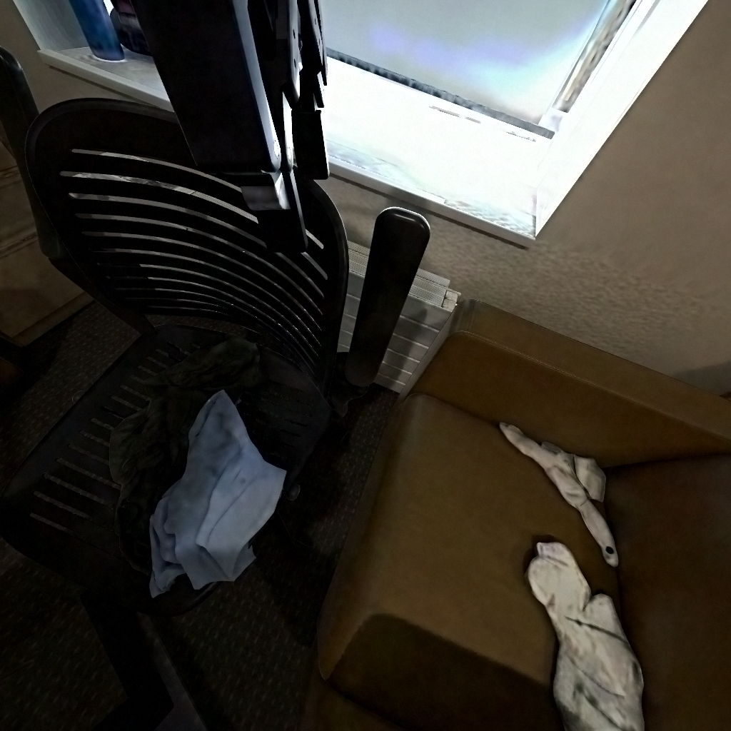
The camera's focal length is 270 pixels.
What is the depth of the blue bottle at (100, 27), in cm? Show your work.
Real size ≈ 7.2 cm
Edges: (84, 35), (111, 22)
Size in pixels = √((111 - 84)² + (35 - 22)²) = 30 px
Depth = focal length × real size / size in pixels = 270 × 7.2 / 30 = 64.8 cm
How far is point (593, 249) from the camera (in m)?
0.561
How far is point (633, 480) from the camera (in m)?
0.586
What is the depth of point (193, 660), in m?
0.689
